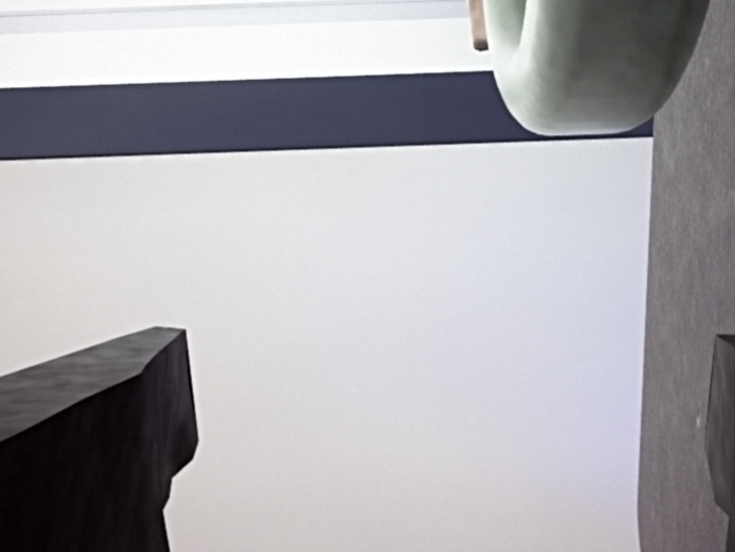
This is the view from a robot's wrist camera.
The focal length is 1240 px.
What is the distance that the fingertips are from the spot at (499, 42) in meters? Round it. Leave out the unit.
0.03

